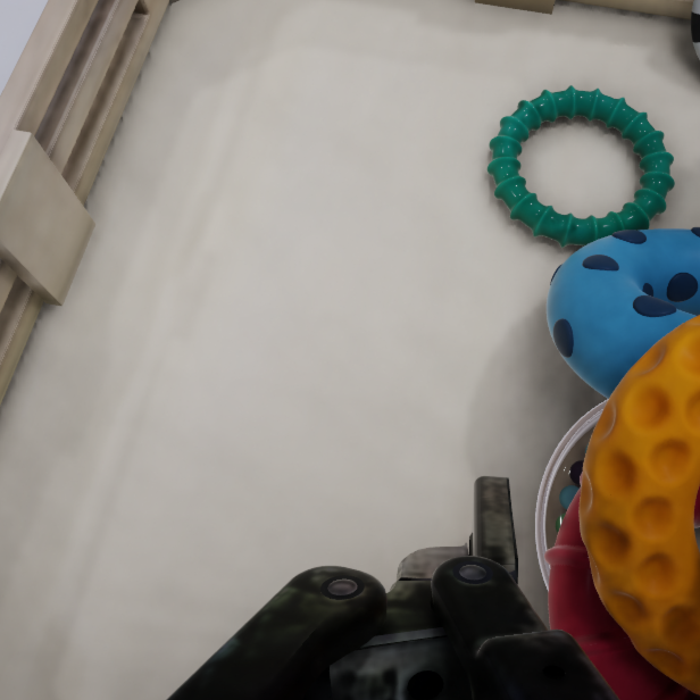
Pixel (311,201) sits 10.8 inches from the camera.
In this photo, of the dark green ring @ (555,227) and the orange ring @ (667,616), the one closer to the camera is the orange ring.
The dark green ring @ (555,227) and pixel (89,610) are 6.9 inches apart.
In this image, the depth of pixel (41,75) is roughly 9.3 inches.
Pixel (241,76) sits 11.6 inches from the camera.
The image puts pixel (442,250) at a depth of 10.4 inches.
